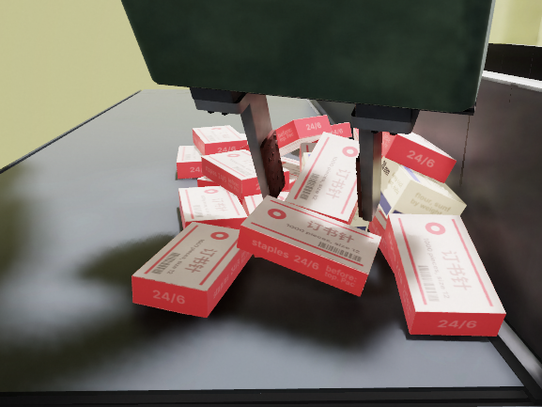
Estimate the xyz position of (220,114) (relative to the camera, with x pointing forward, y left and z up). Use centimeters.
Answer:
(74.4, 7.6, 13.4)

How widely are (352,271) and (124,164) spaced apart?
0.298 m

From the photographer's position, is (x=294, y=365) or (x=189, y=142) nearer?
(x=294, y=365)

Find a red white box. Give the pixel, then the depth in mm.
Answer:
[270,230], 253 mm

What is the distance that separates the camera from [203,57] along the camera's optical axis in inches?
8.55

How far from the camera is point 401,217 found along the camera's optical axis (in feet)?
0.850

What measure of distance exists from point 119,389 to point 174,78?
13.7cm

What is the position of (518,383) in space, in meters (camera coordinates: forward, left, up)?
(0.187, -0.094, -0.068)

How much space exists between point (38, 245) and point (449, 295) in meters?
0.232

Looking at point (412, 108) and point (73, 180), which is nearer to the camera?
point (412, 108)

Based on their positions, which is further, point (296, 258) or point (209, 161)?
point (209, 161)

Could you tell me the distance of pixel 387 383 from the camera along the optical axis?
18.7 centimetres

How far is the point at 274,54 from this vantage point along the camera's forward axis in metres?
0.201

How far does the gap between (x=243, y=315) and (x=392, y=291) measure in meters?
0.078

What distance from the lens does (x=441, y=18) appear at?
0.536ft

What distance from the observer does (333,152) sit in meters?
0.310

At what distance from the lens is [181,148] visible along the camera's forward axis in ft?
1.561

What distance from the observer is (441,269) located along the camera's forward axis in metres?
0.227
